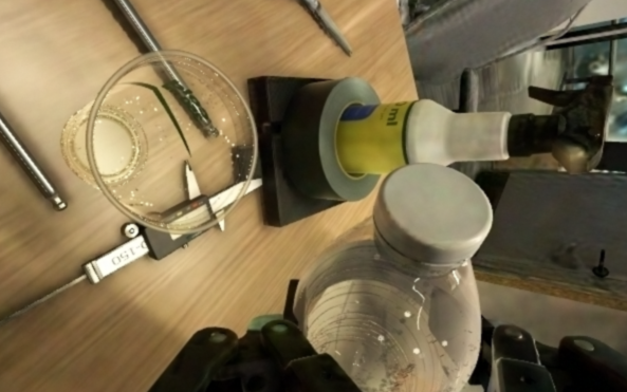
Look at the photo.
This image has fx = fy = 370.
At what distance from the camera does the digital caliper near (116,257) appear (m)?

The depth is 0.269 metres.

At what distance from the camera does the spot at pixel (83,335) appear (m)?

The depth is 0.261 metres.

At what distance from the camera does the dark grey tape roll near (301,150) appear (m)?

The depth is 0.349 metres.

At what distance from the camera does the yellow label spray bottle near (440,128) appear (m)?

The depth is 0.309 metres.

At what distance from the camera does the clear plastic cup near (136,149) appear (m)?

The depth is 0.278 metres.

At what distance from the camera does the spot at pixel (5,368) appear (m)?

The depth is 0.228 metres.

